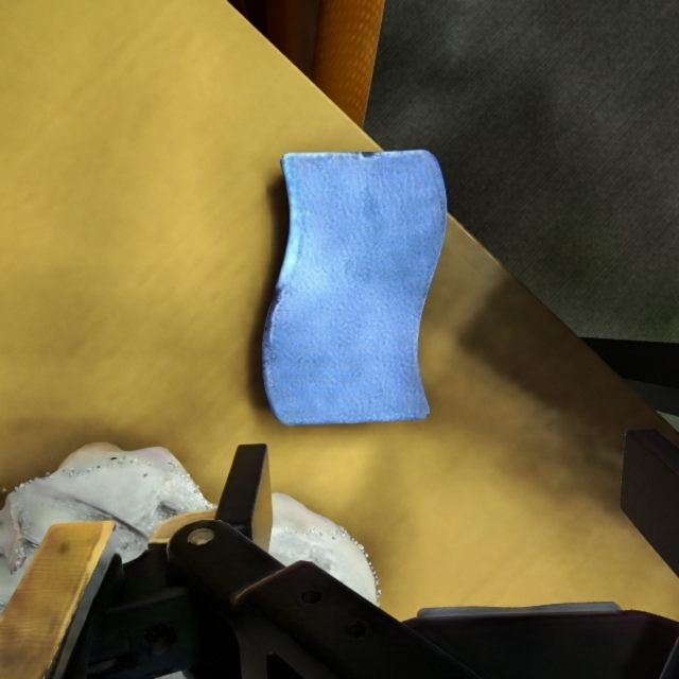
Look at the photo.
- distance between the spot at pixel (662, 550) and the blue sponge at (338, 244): 0.156 m
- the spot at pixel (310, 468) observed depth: 0.274 m
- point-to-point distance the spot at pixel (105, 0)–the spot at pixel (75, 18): 0.014 m
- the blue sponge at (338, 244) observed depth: 0.251 m
